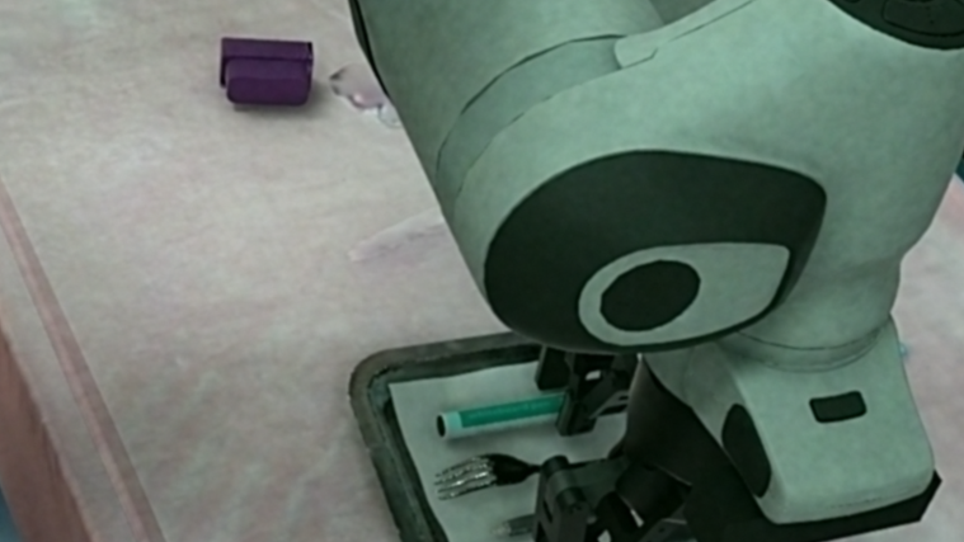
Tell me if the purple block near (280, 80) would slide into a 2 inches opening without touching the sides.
nope
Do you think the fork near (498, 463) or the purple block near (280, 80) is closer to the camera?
fork
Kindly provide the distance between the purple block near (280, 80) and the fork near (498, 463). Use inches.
13.8
